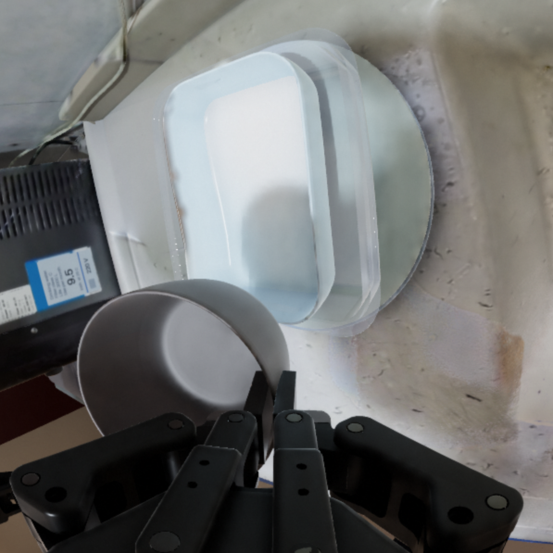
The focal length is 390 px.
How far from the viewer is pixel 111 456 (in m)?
0.09

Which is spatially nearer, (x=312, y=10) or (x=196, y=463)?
(x=196, y=463)

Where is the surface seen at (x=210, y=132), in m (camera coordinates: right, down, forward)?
(-0.059, -0.129, 0.334)

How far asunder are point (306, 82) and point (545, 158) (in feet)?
0.74

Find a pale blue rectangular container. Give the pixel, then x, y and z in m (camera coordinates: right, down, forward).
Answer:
(225, 195), at (-0.046, -0.072, 0.348)

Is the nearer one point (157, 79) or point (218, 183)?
point (218, 183)

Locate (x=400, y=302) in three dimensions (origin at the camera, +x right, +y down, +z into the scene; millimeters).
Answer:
(101, 21, 311)

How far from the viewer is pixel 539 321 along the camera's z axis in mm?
289

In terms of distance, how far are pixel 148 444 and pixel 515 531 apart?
339mm

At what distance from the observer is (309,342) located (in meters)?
0.38

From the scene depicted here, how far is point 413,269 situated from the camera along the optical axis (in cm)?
27.6

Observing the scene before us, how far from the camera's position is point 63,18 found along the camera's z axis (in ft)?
0.93

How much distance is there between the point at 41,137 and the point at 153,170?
0.909 ft

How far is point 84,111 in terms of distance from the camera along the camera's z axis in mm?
471

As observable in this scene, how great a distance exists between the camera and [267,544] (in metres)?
0.07

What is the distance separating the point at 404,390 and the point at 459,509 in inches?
10.74

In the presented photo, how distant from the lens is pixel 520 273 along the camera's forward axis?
273 millimetres

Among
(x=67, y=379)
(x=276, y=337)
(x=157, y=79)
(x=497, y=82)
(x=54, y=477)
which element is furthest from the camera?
(x=67, y=379)
